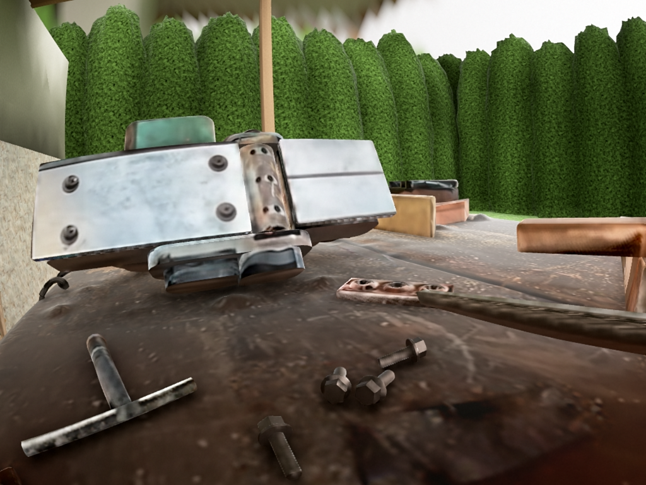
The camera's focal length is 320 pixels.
what is distance of the electric planer near (273,210) to the camera
(Unit: m) Leave out the unit.
0.254
Estimate depth: the small steel screw near (414,351). (Unit: m) Leave out the unit.
0.142
How far back from the lens is the point at (98,398) in m? Leave out the unit.
0.113
